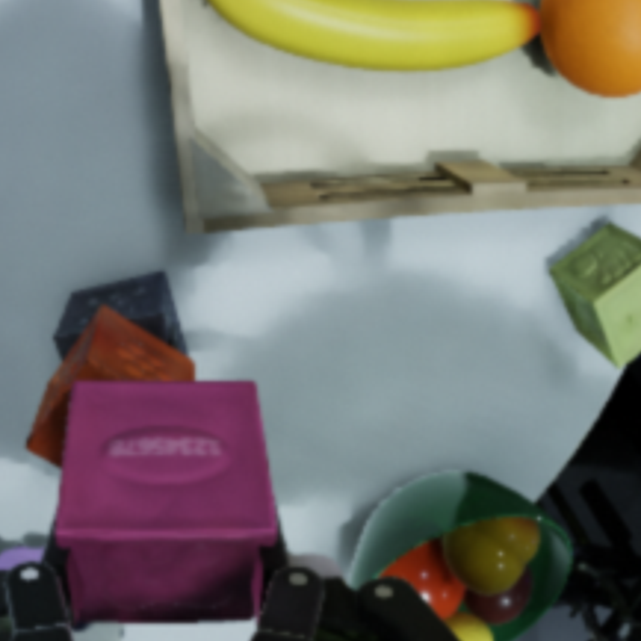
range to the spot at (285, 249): 34.3 centimeters.
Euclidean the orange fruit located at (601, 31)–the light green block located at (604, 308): 14.9 centimeters.
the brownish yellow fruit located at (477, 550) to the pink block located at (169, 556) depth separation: 20.1 centimeters.
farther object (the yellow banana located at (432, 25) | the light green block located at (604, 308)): The light green block.
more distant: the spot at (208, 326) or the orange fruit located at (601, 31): The spot at (208, 326).
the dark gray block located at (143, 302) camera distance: 30.5 centimeters.
